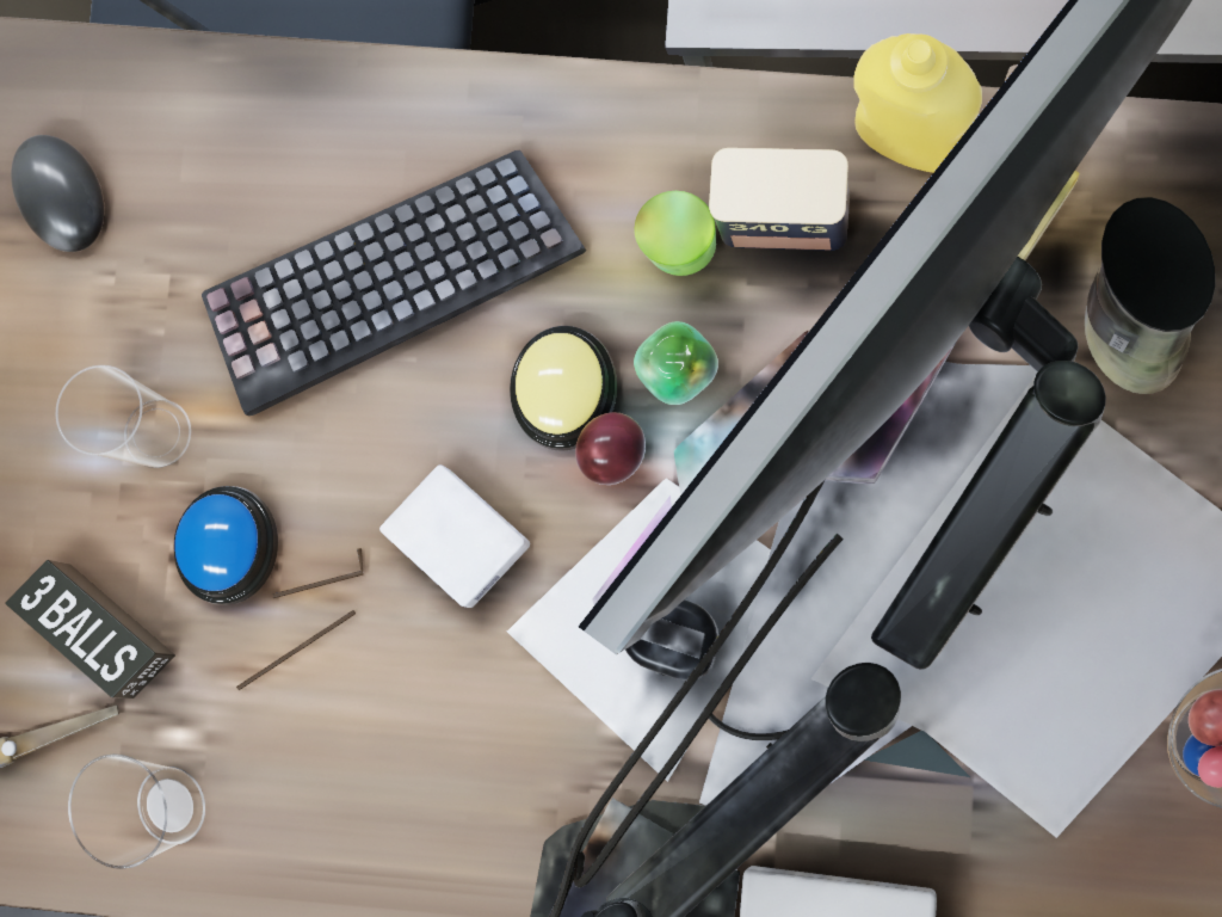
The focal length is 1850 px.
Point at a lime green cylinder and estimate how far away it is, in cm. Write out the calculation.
Pixel: (664, 239)
Edge pixels: (674, 191), (674, 274)
Span in the image = 274 - 191 = 83 px
Actual span: about 6.6 cm
Distance from the camera = focal length * actual span / span in the image = 1850 * 6.6 / 83 = 147.1 cm
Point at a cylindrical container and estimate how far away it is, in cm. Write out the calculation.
Pixel: (1153, 327)
Edge pixels: (1093, 282), (1206, 310)
Span in the image = sqrt((1206 - 1093)^2 + (310 - 282)^2) = 116 px
Actual span: about 7.9 cm
Distance from the camera = focal length * actual span / span in the image = 1850 * 7.9 / 116 = 126.0 cm
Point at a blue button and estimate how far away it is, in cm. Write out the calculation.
Pixel: (223, 546)
Edge pixels: (225, 486), (225, 605)
Span in the image = 605 - 486 = 119 px
Actual span: about 9.6 cm
Distance from the camera = focal length * actual span / span in the image = 1850 * 9.6 / 119 = 149.2 cm
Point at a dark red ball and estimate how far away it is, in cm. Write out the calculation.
Pixel: (603, 453)
Edge pixels: (584, 475), (637, 422)
Span in the image = sqrt((637 - 584)^2 + (475 - 422)^2) = 75 px
Actual span: about 5.8 cm
Distance from the camera = focal length * actual span / span in the image = 1850 * 5.8 / 75 = 143.1 cm
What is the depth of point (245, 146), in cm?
154.5
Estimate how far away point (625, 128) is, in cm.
149.6
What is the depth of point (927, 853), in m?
1.380
